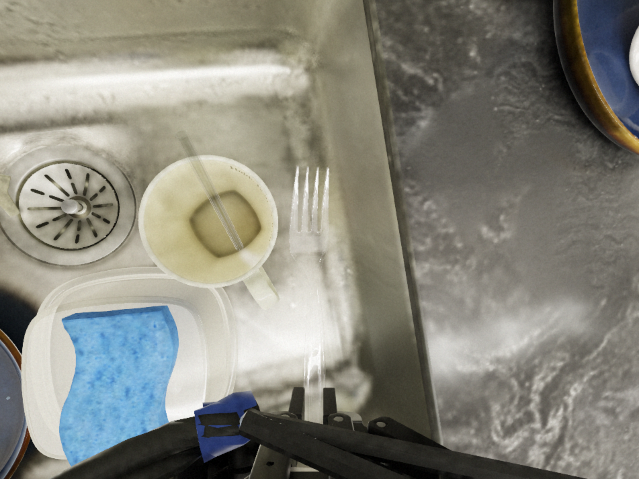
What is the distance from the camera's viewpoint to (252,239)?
31.9 cm

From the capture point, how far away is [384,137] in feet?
0.697

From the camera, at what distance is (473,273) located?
0.217m

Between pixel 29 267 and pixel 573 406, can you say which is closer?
pixel 573 406

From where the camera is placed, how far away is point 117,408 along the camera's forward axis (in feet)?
0.762

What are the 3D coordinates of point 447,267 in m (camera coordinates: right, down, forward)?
(0.090, 0.020, 0.212)

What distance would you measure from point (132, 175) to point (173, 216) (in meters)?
0.081

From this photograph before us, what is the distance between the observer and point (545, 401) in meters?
0.236

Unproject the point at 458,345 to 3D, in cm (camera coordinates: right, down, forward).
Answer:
(10.0, 7.6, 21.7)

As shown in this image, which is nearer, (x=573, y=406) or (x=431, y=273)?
(x=431, y=273)

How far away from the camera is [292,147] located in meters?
0.331

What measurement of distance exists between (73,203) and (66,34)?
0.142 metres

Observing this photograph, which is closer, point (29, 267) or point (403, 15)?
point (403, 15)

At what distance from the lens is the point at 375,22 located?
7.71 inches

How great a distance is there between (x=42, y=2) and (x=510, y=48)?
1.066ft

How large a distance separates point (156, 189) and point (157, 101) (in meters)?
0.139

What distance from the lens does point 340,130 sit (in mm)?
292
